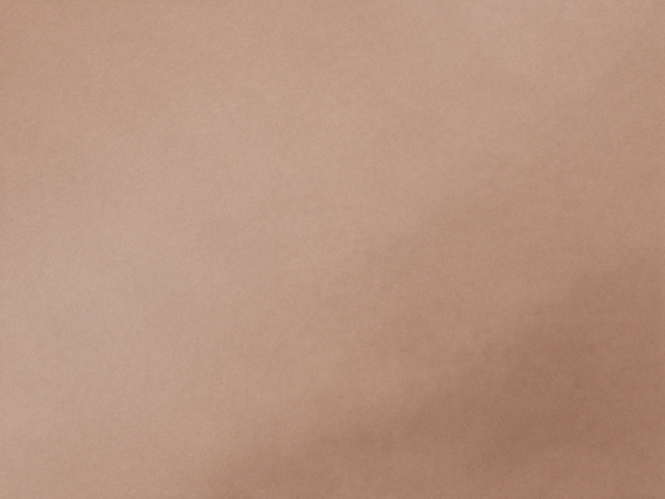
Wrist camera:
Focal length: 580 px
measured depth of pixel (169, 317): 220 millimetres
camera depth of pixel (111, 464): 219 millimetres
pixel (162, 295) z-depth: 220 millimetres
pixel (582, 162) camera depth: 222 millimetres
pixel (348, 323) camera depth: 220 millimetres
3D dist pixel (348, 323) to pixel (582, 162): 109 millimetres
